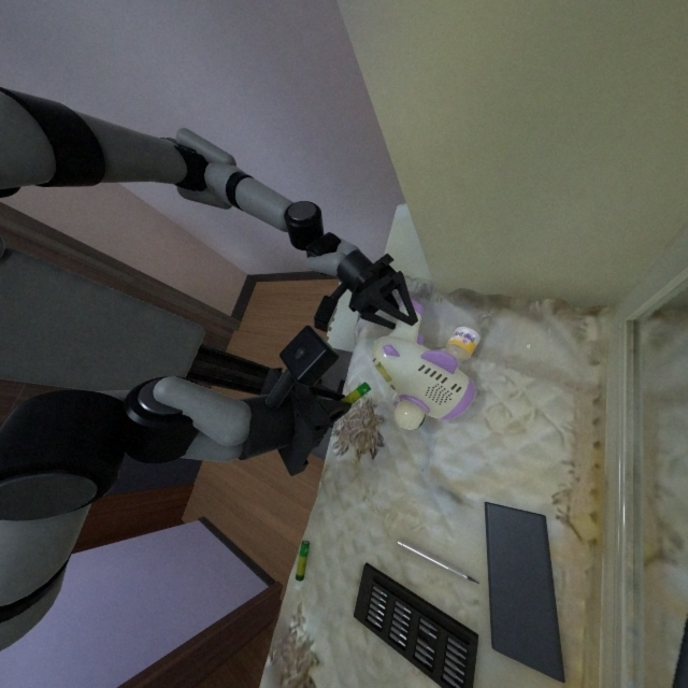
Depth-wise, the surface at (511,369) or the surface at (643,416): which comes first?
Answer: surface at (643,416)
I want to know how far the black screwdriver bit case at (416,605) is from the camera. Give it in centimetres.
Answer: 31.7
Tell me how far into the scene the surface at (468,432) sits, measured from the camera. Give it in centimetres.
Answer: 35.6
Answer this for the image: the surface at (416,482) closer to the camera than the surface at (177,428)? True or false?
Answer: False.
